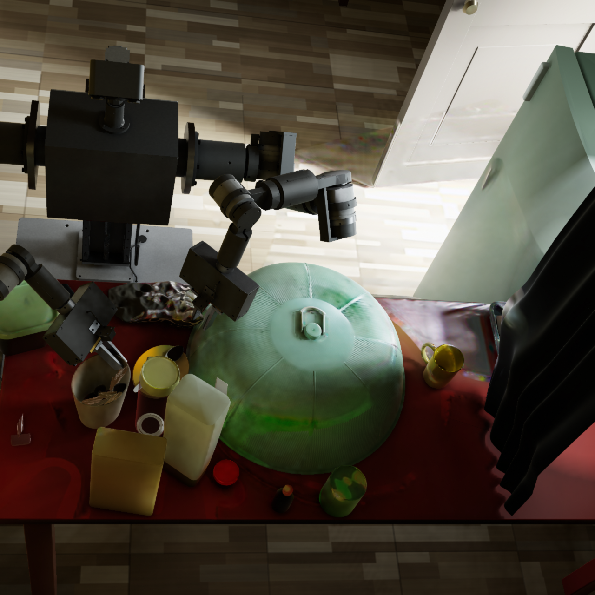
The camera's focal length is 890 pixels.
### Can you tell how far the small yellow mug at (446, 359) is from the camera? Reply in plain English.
About 219 centimetres.

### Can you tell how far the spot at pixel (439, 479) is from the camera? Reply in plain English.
About 205 centimetres.

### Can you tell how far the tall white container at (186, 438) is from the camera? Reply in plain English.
About 173 centimetres.

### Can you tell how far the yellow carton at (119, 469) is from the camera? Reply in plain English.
About 167 centimetres.

